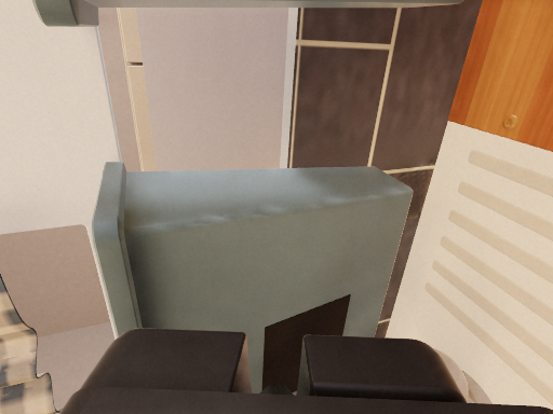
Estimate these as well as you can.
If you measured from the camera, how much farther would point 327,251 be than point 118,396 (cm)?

10.4 centimetres.

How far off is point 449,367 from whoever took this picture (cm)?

15.9 centimetres.

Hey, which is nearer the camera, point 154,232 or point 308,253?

Point 154,232.

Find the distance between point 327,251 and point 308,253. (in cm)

1.1 centimetres.

